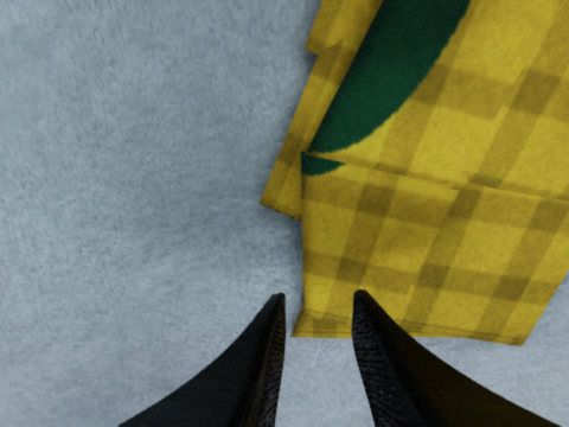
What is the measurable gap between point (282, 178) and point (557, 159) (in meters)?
0.116

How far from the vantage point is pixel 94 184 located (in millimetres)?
148

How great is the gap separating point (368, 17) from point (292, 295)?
0.141 m

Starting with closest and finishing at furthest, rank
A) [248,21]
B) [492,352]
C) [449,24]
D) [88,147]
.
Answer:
1. [449,24]
2. [248,21]
3. [88,147]
4. [492,352]

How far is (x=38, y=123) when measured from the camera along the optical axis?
14.0cm

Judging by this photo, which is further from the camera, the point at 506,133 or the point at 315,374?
the point at 315,374

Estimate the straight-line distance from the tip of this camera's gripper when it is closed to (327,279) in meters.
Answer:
0.035

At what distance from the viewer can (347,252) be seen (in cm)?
13.5

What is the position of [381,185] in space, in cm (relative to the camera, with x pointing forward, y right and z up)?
(12.1, 4.4, 1.2)

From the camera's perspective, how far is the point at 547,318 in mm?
154

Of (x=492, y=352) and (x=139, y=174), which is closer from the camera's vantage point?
(x=139, y=174)

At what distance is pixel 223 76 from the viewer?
12.5 cm

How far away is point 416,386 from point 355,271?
0.281ft

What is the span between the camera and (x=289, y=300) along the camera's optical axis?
0.163m

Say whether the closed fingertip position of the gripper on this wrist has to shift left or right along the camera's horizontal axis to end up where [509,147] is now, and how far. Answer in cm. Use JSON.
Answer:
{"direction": "right", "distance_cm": 7.8}

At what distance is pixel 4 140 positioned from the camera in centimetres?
14.4

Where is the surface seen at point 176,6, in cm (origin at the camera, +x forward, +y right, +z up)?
(11.8, -4.6, 8.8)

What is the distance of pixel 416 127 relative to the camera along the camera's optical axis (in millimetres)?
109

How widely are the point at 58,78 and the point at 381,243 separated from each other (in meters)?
0.171

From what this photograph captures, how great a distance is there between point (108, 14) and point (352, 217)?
0.140m

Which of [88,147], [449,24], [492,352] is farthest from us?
[492,352]

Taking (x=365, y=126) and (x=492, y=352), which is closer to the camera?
(x=365, y=126)

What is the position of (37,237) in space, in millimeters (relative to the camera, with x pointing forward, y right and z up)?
(162, -141, -14)

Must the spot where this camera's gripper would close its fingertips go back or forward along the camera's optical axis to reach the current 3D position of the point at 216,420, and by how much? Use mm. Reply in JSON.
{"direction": "back", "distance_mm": 63}

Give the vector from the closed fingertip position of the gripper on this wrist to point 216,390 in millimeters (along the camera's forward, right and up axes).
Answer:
(-54, -28, 5)

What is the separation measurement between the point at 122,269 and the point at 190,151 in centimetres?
8.5

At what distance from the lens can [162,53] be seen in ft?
0.408
